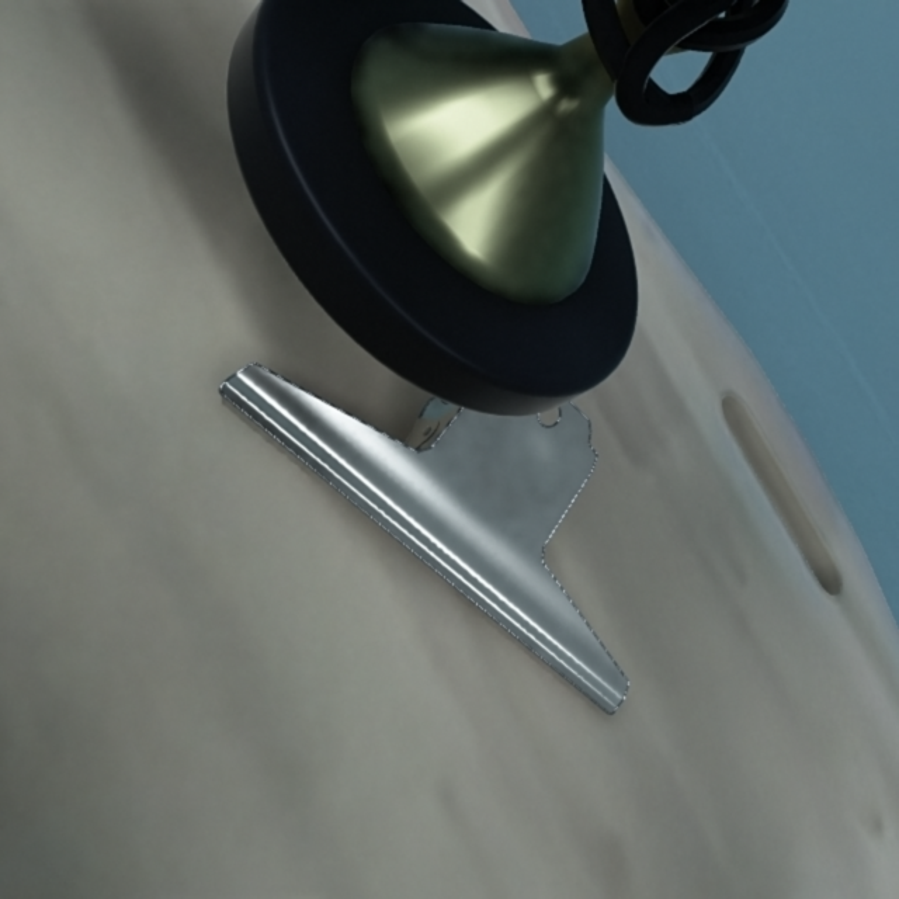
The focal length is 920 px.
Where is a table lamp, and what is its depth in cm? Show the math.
Pixel: (370, 198)
Endpoints: (507, 32), (507, 417)
Size in pixels = 417 - 32 = 385 px
Physical size ≈ 9.2 cm
Distance = focal length × physical size / size in pixels = 920 × 9.2 / 385 = 22.0 cm
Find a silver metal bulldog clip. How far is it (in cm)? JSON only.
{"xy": [510, 485], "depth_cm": 31.5}
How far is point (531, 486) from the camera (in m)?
0.318
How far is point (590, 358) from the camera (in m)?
0.245
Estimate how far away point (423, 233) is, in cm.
21.6
